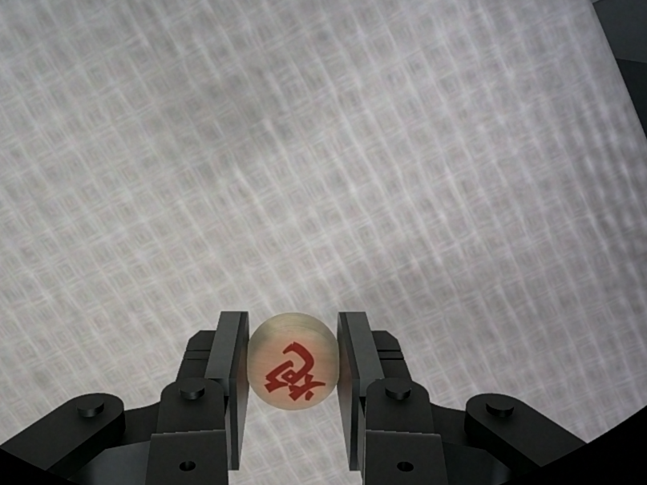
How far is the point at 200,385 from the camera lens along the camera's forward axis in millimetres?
134

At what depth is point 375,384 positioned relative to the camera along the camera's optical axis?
5.45 inches

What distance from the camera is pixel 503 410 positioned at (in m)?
0.128

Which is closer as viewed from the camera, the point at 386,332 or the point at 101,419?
the point at 101,419

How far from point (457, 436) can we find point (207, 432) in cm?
4.7

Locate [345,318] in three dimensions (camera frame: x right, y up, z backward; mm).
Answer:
(5, -18, -170)

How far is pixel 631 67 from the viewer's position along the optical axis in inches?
23.40

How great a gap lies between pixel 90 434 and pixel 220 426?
0.073ft

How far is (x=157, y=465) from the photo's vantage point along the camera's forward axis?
10.4 cm

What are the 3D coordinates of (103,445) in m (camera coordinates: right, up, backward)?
(-0.039, -0.036, -0.122)

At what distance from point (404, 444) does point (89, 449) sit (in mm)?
54

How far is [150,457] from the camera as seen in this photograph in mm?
106

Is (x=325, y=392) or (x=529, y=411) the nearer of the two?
(x=529, y=411)

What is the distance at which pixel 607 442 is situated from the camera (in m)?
0.016

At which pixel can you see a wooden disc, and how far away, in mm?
(299, 353), 171 mm

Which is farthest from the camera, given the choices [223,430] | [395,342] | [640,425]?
[395,342]

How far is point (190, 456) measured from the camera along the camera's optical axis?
10.6cm
